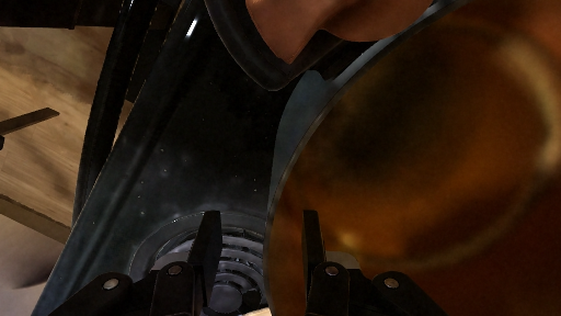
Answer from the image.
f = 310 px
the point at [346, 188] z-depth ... 256 millimetres
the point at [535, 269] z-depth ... 229 millimetres
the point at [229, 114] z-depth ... 238 millimetres
